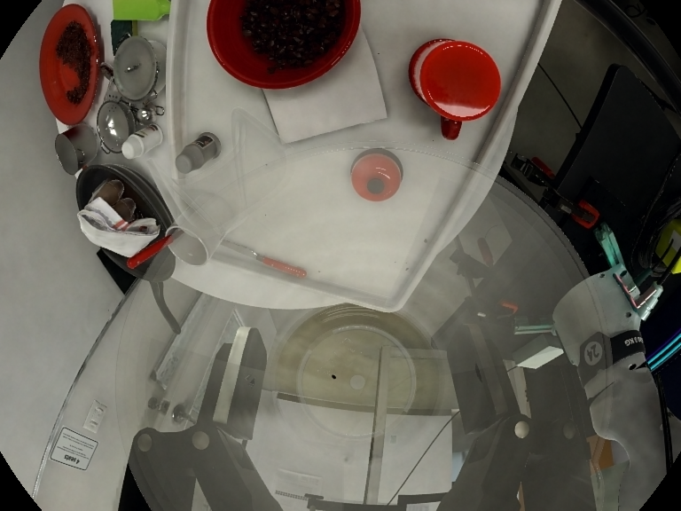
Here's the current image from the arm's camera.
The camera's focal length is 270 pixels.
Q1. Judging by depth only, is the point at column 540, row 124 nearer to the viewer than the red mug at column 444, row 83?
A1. no

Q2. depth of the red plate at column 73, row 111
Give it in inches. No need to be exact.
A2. 11 in

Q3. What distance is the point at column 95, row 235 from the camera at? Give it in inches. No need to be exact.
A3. 16 in

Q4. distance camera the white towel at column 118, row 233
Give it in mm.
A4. 406 mm

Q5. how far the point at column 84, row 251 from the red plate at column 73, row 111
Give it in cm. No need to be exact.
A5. 46 cm

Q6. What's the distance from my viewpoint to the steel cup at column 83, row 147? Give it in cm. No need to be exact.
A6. 32 cm

